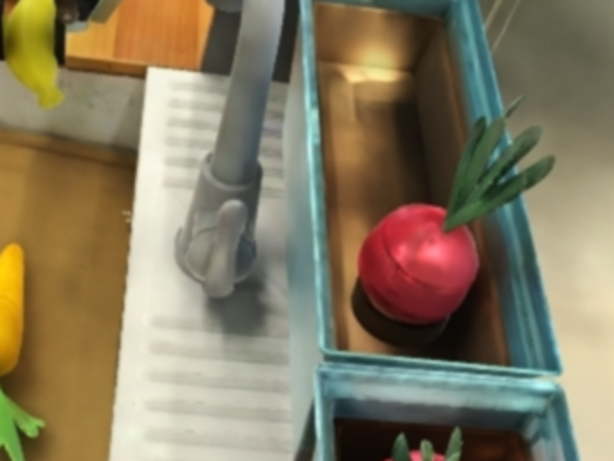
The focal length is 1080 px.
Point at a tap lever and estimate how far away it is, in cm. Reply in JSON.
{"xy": [213, 249], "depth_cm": 58.3}
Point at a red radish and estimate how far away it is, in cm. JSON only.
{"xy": [409, 254], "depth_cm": 46.4}
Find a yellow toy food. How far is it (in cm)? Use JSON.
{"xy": [22, 62], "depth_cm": 64.8}
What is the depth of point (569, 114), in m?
1.697
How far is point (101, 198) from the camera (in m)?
0.805
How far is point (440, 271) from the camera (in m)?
0.463
